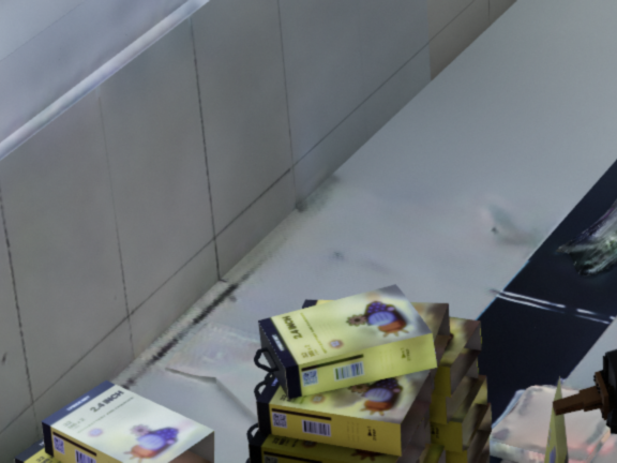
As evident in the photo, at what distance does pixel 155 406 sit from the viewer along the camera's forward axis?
2.75 m

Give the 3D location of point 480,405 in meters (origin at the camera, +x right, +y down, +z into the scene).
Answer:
(0.225, 0.227, 3.017)

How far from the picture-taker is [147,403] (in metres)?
2.76

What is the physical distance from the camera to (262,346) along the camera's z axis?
281.6cm

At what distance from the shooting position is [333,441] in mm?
2734

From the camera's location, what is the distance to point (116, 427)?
2722 millimetres

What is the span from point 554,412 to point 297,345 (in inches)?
16.62

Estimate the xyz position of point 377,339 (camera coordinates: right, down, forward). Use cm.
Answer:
(8.3, 12.9, 275.7)

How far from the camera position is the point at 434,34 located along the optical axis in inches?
169.08

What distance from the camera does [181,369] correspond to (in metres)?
3.53

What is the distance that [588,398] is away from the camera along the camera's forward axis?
2.87 m

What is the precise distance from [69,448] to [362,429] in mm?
347

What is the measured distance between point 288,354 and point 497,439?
63.3 centimetres

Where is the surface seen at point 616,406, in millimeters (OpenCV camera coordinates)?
(383, 218, 2870)

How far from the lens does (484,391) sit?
9.873 feet

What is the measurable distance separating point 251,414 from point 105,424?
70.3 cm

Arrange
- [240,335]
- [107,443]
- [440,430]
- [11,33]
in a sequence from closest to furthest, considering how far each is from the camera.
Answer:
[107,443] < [440,430] < [11,33] < [240,335]

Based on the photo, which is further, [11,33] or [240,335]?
[240,335]

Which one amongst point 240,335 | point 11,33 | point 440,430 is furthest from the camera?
point 240,335

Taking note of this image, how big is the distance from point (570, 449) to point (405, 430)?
0.57 metres

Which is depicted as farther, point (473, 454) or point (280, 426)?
point (473, 454)

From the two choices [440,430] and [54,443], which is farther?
[440,430]

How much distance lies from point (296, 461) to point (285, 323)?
17.3 centimetres
